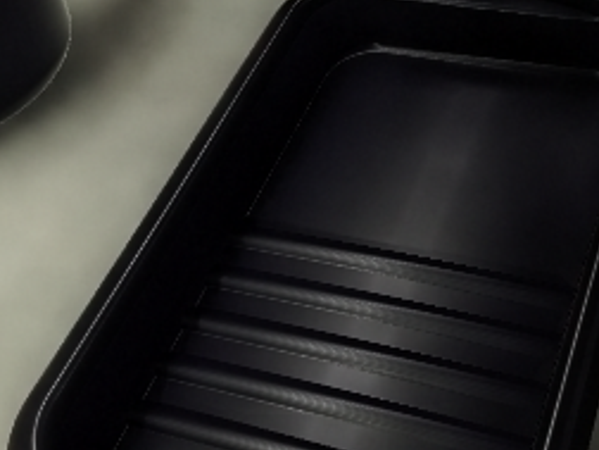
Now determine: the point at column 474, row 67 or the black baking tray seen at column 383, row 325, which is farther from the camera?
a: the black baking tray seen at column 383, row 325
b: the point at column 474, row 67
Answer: b: the point at column 474, row 67
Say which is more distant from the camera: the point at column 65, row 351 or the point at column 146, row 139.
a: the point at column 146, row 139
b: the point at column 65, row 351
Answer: a: the point at column 146, row 139
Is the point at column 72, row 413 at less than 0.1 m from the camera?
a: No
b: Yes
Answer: a: No
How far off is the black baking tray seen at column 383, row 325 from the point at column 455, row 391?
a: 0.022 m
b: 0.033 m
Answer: b: 0.033 m
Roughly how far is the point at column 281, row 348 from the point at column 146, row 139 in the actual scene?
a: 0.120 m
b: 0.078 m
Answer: a: 0.120 m
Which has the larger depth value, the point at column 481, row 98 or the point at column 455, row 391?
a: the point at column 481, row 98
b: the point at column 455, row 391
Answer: a: the point at column 481, row 98
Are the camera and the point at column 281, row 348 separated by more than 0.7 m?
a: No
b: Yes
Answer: a: No
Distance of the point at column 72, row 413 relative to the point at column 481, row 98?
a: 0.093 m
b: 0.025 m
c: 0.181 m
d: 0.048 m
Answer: c: 0.181 m
